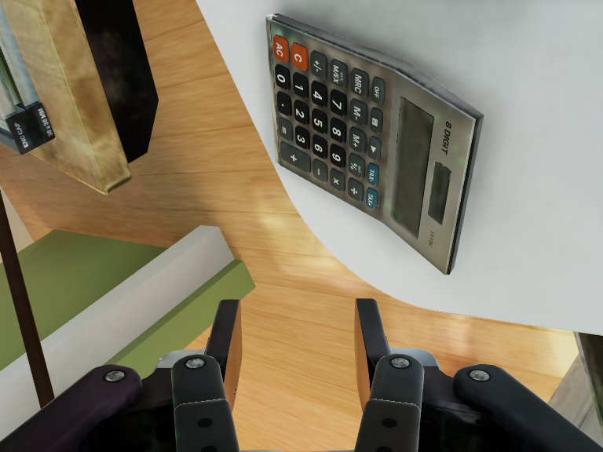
(1) How far off are the gripper fingertips from the silver calculator at (429, 143)?
[A] 24.6 centimeters
[B] 14.3 centimeters
Solution: B
(2) quick check: the spot at pixel (477, 295) left or right of the tool tip
[A] left
[B] right
Solution: B
(3) How far does the spot at pixel (477, 295) lie from the point of view of this shot?
[A] 60.1 centimeters
[B] 38.7 centimeters
[C] 93.4 centimeters
Solution: B
